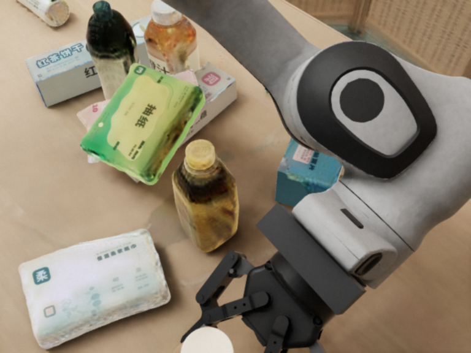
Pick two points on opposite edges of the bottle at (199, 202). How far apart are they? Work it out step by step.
Actual size ≈ 7.5 cm
Opposite edges: (176, 206), (237, 198)
Apparent size = √((237 - 176)² + (206 - 198)²) = 62 px
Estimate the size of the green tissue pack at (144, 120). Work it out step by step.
Actual size ≈ 13.9 cm
Opposite edges: (115, 167), (172, 76)
Apparent size = √((172 - 115)² + (167 - 76)²) = 107 px
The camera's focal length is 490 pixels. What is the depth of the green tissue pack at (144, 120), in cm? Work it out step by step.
Depth = focal length × actual size / apparent size = 490 × 13.9 / 107 = 63.7 cm
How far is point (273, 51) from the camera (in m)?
0.476
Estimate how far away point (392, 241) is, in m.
0.382
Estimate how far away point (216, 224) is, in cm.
55.8
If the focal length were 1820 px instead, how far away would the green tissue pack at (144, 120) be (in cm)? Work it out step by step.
Depth = focal length × actual size / apparent size = 1820 × 13.9 / 107 = 236.4 cm
